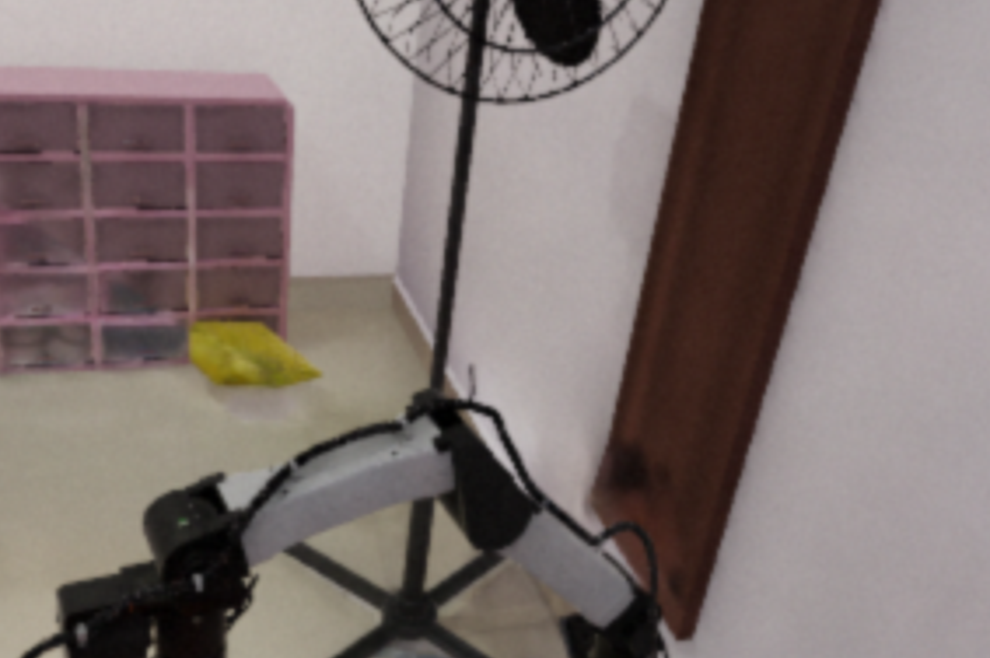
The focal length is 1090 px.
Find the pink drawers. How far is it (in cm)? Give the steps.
Pixel: (120, 197)
Edges: (64, 66), (64, 371)
Apparent size = 371 − 66 = 305 px
Actual size ≈ 66.8 cm
Depth = focal length × actual size / apparent size = 1090 × 66.8 / 305 = 238.7 cm
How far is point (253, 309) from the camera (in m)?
2.596
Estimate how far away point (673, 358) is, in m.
1.475
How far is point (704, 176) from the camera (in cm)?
137.3
